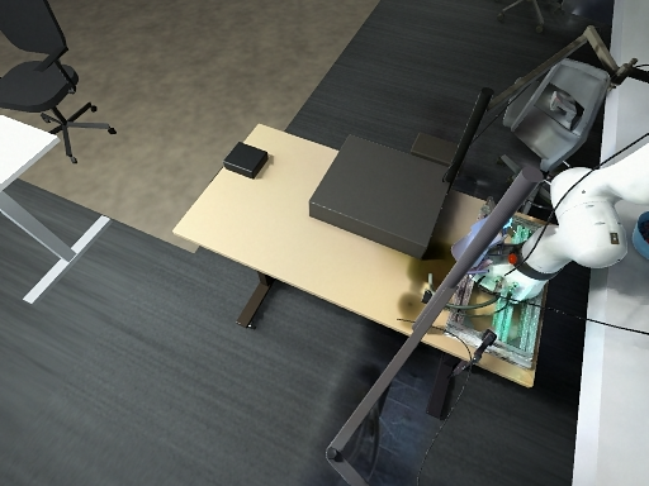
What is the depth value of point column 406, row 275 (m)? Reply in plain English.
The photo places point column 406, row 275 at a depth of 1.19 m.
Pick the farther one: the dark rectangular block @ column 430, row 151 or the blue bowl @ column 643, row 248. Reply in plain English.
Of the pair the dark rectangular block @ column 430, row 151 and the blue bowl @ column 643, row 248, the one farther out is the dark rectangular block.
Point column 289, row 399 is how far from the camera (m)? Reply in plain English.
Point column 289, row 399 is at a depth of 1.87 m.
